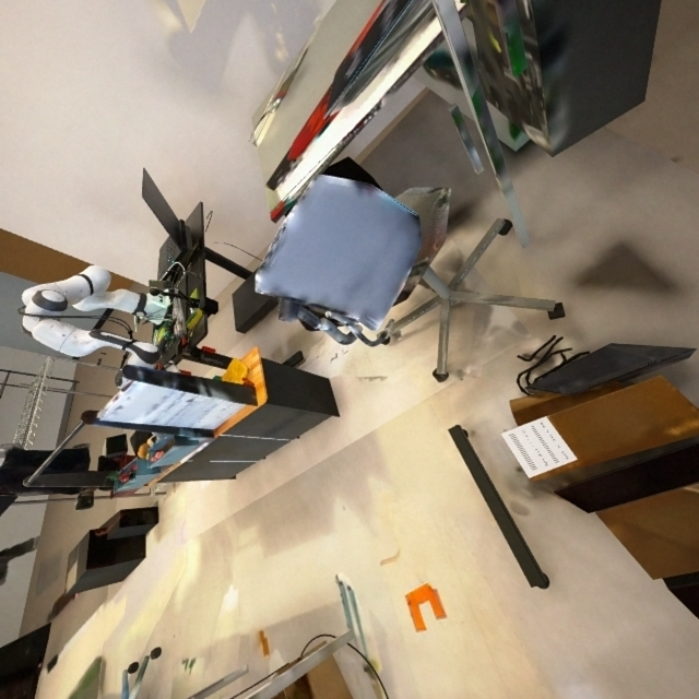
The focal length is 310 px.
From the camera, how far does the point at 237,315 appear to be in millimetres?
2536

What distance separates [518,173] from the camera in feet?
5.01

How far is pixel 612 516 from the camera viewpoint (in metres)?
0.85

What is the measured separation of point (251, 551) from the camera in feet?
6.27

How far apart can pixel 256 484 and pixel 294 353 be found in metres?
0.92

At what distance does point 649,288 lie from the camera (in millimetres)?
1095

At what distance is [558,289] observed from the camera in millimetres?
1272

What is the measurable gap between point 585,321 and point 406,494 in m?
1.04

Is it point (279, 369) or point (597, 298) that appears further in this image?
point (279, 369)

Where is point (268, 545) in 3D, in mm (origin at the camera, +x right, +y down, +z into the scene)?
(-490, 1179, 1843)

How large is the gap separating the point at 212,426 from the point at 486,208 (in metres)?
1.76

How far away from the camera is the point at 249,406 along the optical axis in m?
1.38

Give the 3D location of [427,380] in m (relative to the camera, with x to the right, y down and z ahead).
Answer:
(0.386, 0.154, 1.514)

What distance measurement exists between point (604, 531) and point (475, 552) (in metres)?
0.44

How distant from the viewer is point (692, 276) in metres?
1.03

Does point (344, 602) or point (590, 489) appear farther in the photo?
point (344, 602)

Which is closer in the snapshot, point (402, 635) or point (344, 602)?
point (402, 635)
